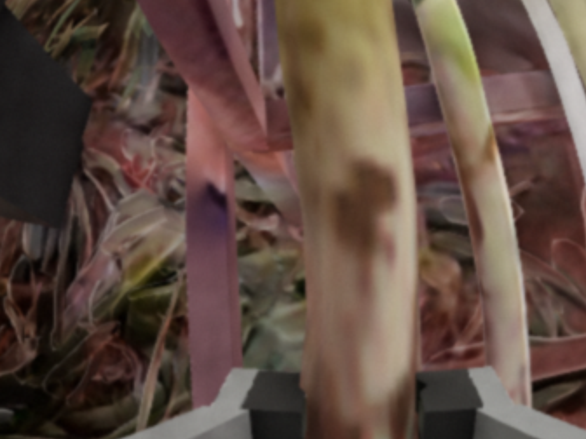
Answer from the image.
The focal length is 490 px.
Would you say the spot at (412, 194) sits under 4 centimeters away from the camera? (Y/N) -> N
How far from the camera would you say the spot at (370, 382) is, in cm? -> 7.5 centimeters
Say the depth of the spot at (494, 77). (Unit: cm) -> 22.3 centimeters
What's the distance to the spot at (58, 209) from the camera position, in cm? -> 45.0 centimeters
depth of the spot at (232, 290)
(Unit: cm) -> 22.9 centimeters
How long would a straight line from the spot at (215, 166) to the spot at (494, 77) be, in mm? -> 147 millimeters
